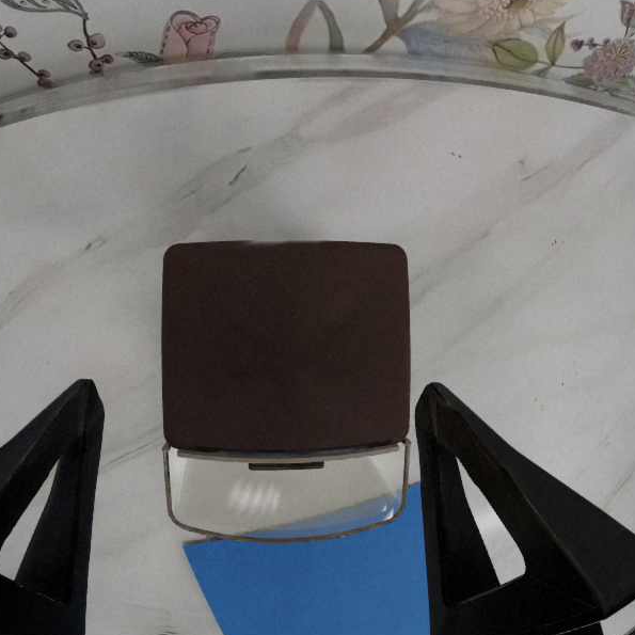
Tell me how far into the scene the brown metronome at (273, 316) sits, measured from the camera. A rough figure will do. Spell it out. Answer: five centimetres
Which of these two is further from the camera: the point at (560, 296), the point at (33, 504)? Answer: the point at (560, 296)
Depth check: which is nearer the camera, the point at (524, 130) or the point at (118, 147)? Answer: the point at (118, 147)
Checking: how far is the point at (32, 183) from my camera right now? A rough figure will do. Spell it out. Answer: twenty-three centimetres
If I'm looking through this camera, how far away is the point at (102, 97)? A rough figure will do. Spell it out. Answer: twenty-six centimetres
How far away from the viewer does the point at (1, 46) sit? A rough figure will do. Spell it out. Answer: eighteen centimetres
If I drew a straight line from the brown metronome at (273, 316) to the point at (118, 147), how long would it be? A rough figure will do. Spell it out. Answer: twenty-six centimetres
